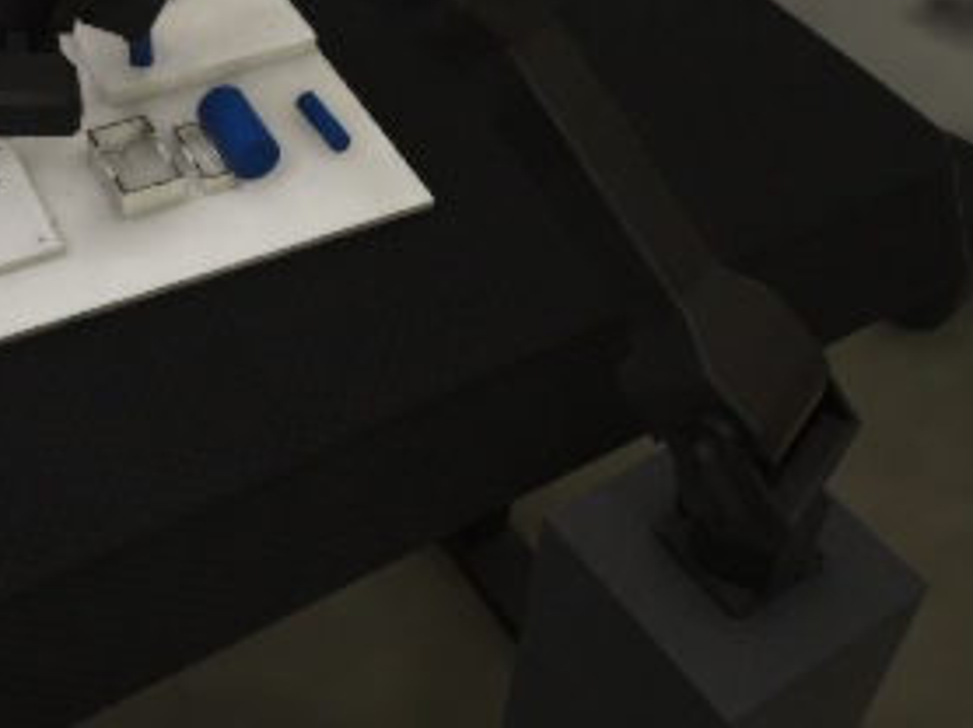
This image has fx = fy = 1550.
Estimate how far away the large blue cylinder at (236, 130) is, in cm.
100.8
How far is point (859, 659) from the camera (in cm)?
79.1
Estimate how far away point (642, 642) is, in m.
0.767
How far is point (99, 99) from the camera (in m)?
1.025
